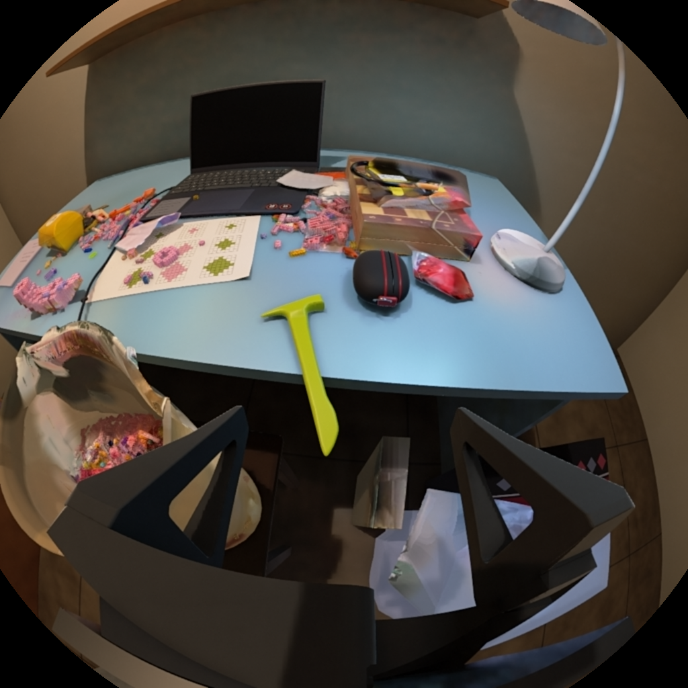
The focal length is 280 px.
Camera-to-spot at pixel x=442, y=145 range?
25.6 inches
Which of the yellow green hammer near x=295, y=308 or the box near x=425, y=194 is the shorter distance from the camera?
the yellow green hammer
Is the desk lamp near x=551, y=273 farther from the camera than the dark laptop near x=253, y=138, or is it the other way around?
the dark laptop
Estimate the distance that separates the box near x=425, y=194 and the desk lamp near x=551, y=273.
9.2 inches
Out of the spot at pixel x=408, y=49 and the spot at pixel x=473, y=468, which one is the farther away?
the spot at pixel x=408, y=49
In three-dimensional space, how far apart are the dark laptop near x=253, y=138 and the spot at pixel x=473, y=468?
28.1 inches
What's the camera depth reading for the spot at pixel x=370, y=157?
19.9 inches
